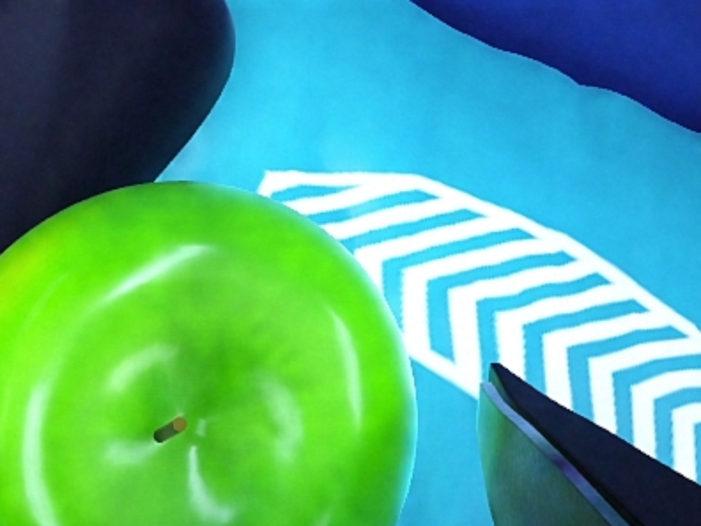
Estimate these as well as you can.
need to line the fingers up with the surface at (264, 174), which way, left or right? -> right
The surface at (539, 358) — left of the gripper or not? -> no
Looking at the image, is the surface at (694, 54) situated on the gripper's left or right? -> right
